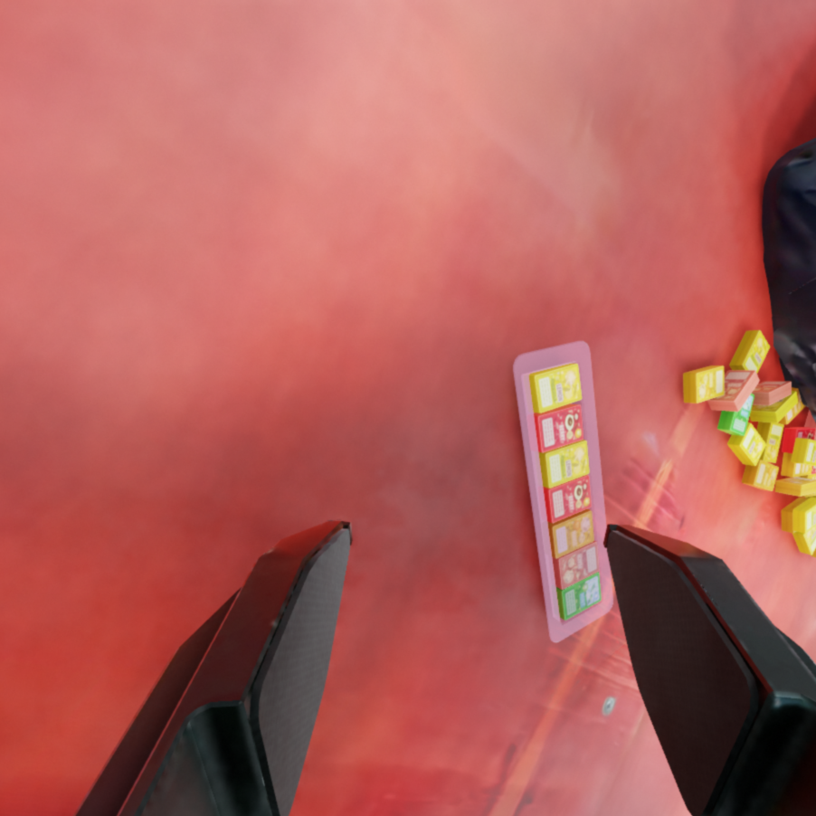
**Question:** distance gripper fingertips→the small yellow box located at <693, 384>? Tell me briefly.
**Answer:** roughly 8.0 inches

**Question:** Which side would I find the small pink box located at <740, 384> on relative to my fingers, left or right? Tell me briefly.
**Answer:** Should be right.

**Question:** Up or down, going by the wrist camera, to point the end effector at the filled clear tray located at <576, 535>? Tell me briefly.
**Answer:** Down, in its own frame.

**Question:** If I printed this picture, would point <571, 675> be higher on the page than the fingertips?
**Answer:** No.

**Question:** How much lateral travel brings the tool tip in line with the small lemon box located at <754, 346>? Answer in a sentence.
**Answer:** It's 6.5 inches right.

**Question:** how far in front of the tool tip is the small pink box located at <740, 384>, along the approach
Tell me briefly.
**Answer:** 6.9 inches forward.

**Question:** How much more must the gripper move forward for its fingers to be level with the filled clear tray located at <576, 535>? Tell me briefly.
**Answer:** 4.0 inches ahead.

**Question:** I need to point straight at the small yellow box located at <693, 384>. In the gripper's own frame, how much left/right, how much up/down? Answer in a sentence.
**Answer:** Shift 4.7 inches right and 0.7 inches down.

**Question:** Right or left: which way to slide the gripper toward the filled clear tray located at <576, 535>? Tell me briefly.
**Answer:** right

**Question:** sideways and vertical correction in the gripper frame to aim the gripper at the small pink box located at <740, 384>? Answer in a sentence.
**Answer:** Move 5.9 inches right and 0.9 inches down.

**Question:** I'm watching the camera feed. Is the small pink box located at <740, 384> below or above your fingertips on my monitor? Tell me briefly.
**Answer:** The small pink box located at <740, 384> appears above the fingertips in the shot.

